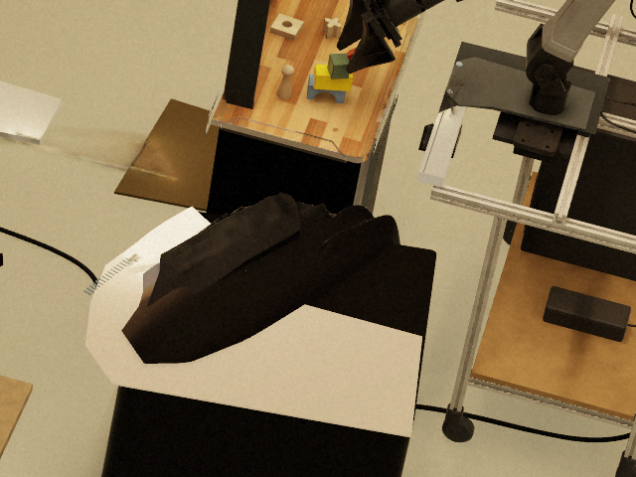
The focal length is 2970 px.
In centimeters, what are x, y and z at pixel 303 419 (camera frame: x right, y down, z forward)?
(-2.1, 26.4, 432.2)

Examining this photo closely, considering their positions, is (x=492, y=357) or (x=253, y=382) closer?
(x=253, y=382)

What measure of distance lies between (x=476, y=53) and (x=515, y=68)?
6.9cm

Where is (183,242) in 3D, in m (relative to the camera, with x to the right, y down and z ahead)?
(-0.204, 0.007, 4.500)

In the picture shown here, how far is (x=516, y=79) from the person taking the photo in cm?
482.7

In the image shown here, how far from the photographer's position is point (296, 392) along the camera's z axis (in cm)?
434.0

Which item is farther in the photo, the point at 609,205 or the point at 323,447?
the point at 609,205

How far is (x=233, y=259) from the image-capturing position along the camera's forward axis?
447.7 centimetres

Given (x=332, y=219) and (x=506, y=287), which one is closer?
(x=332, y=219)

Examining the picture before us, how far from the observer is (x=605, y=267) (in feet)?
16.704

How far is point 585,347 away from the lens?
496.2cm

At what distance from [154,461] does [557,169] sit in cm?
96.8

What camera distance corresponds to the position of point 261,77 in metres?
4.791

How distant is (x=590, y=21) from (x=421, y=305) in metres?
0.533

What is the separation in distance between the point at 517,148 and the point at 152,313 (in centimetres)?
71.6

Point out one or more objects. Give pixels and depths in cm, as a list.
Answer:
- wooden square [284, 32]: 486.6 cm
- yellow block [340, 83]: 473.3 cm

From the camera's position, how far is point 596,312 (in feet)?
16.317

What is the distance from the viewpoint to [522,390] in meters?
4.879
